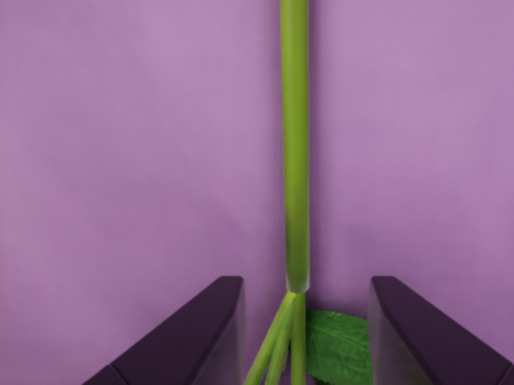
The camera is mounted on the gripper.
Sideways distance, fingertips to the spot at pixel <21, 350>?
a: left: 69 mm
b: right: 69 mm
a
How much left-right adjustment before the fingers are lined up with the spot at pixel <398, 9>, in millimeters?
right: 18 mm
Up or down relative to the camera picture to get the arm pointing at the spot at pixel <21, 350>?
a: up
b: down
b
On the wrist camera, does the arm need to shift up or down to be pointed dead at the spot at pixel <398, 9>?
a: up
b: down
a
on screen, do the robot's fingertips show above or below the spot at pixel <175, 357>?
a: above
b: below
a
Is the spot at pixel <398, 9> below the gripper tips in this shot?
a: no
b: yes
a
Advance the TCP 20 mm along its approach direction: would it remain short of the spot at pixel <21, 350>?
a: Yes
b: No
a
